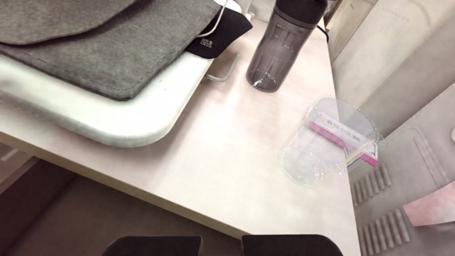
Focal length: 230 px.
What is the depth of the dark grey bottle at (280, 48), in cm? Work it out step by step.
True span ≈ 12.6 cm
Endpoints: (261, 91), (294, 18)
Span in the image = √((294 - 261)² + (91 - 18)²) = 80 px
Depth = focal length · true span / span in the image = 230 · 12.6 / 80 = 36.2 cm
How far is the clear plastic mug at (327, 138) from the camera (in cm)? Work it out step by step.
True span ≈ 11.9 cm
Endpoints: (283, 172), (363, 112)
Span in the image = √((363 - 283)² + (172 - 112)²) = 100 px
Depth = focal length · true span / span in the image = 230 · 11.9 / 100 = 27.4 cm
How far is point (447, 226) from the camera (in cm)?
27.3
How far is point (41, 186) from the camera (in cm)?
30.7
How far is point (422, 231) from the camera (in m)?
0.299
